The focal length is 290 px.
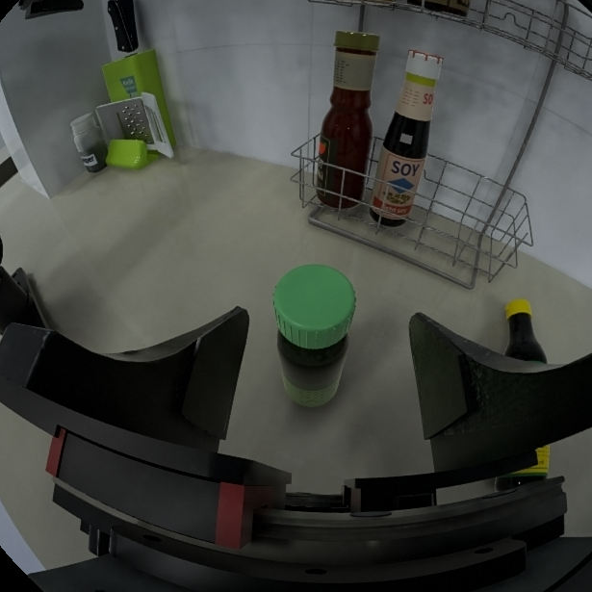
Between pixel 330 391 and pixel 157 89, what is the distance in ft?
1.81

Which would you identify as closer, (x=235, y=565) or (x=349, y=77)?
(x=235, y=565)

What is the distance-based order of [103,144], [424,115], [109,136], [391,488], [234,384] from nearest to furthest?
[391,488]
[234,384]
[424,115]
[103,144]
[109,136]

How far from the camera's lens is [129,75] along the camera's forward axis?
33.5cm

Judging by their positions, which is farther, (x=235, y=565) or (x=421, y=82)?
(x=421, y=82)

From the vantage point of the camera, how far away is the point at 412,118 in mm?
200

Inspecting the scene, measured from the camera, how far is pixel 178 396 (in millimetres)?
85

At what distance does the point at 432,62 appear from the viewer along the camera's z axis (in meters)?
0.15

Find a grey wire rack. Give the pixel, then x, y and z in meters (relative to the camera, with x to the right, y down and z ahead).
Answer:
(375, 246), at (0.088, -0.054, 0.303)

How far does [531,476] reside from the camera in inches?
4.87

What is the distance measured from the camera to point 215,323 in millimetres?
119

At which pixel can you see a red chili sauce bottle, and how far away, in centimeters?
[349,70], 19.4 centimeters

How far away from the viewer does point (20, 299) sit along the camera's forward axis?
0.23 m

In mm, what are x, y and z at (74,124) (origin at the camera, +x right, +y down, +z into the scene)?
(-438, -317, 366)

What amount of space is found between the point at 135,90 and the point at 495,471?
2.021ft

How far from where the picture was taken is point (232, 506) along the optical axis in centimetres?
2.4

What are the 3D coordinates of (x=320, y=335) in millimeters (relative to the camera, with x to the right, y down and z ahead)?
(10, 16, 117)

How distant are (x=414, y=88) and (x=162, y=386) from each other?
0.864 feet

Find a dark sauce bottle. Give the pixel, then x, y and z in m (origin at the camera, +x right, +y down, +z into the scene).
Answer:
(406, 154), at (0.099, -0.129, 0.225)

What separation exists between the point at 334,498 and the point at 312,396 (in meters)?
0.10
